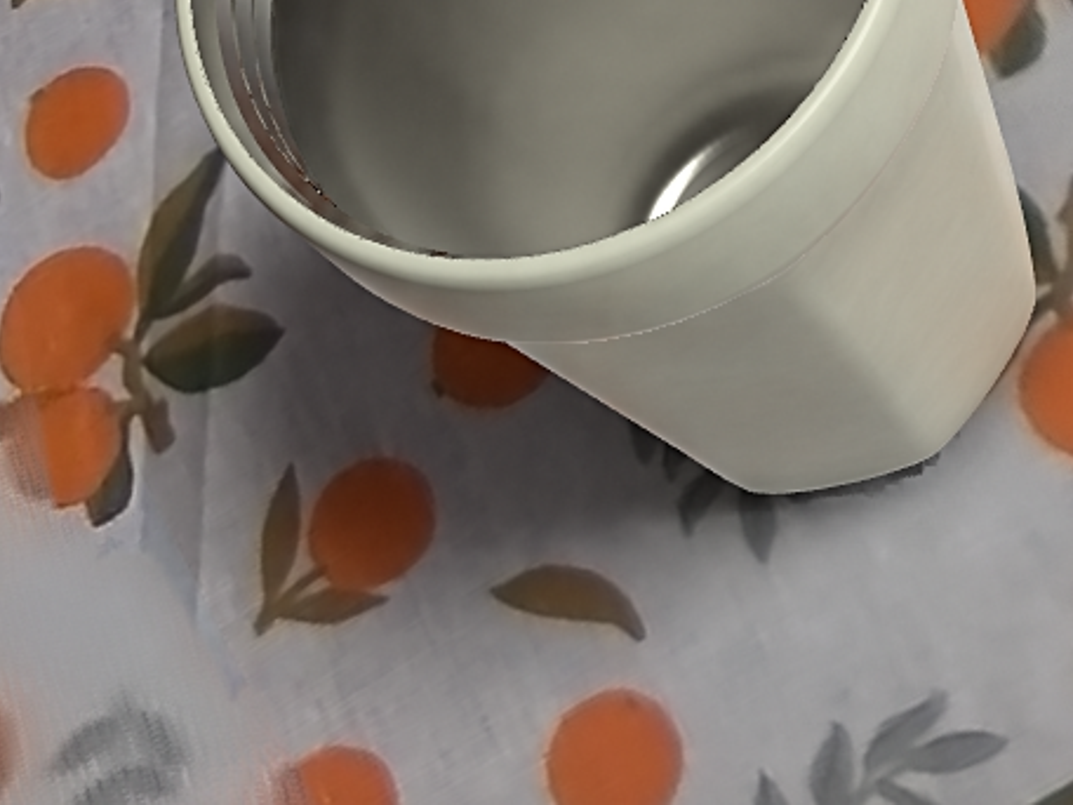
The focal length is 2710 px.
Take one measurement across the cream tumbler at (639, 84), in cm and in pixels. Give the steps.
Actual span ≈ 9.3 cm
Opposite edges: (190, 84), (988, 84)
Span in the image = 988 - 190 = 798 px
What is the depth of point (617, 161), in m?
0.41
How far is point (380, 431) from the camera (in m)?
0.44
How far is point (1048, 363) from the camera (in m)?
0.40
